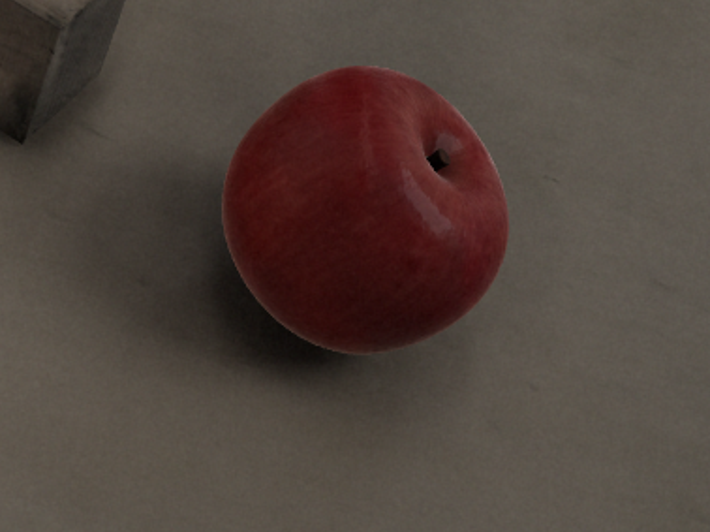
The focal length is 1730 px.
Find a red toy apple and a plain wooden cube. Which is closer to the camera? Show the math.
Red toy apple: at (325, 207), depth ≈ 46.0 cm
Plain wooden cube: at (32, 2), depth ≈ 51.3 cm
Comparison: 46.0 < 51.3
Answer: red toy apple
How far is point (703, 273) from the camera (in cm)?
58.0
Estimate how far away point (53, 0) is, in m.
0.516
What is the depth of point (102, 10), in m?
0.534
